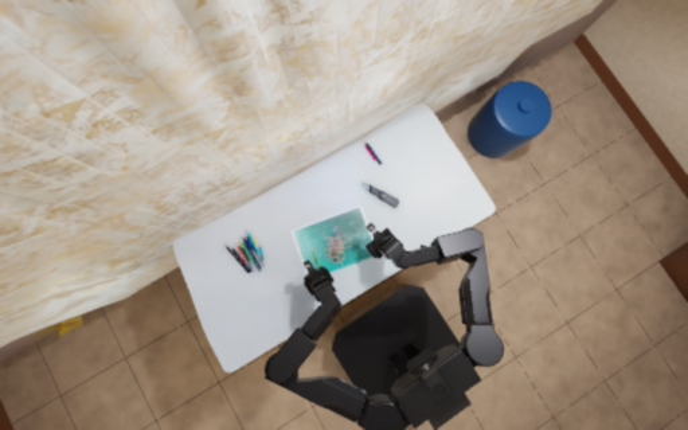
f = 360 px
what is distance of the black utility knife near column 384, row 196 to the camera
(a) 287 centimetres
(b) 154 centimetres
b

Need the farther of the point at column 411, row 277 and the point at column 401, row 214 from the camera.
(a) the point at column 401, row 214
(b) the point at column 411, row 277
b

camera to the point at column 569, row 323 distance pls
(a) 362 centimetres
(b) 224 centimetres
b

